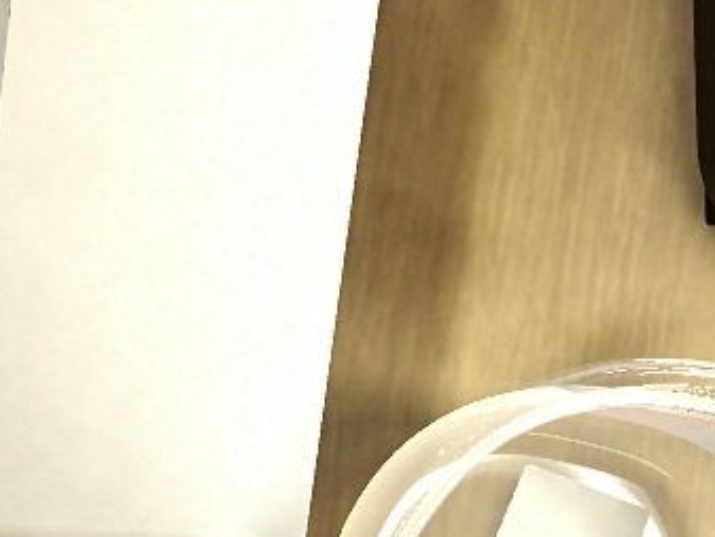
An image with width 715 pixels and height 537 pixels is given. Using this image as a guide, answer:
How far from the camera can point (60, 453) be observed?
0.248 m

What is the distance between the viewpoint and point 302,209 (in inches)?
10.28

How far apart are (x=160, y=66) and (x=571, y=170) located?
5.36 inches

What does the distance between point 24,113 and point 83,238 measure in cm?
2.7

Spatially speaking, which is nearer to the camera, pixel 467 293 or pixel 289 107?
pixel 289 107

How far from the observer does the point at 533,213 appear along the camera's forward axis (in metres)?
0.336

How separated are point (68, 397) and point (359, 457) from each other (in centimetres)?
10.1

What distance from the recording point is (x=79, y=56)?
0.248m

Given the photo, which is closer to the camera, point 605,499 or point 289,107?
point 289,107

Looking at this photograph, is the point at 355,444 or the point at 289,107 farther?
the point at 355,444

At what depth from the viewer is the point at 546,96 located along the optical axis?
1.101 ft

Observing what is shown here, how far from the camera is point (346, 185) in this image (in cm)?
26.4

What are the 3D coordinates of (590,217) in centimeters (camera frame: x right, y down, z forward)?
(7.1, -1.6, 34.0)

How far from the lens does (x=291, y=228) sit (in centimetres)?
26.0

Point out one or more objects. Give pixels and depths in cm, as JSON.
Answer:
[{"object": "white box", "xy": [206, 395], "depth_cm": 25.6}]

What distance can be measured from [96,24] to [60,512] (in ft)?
0.336

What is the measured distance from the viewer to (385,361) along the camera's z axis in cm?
32.5

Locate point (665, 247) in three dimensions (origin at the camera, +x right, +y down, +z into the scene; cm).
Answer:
(9.6, -0.7, 34.7)
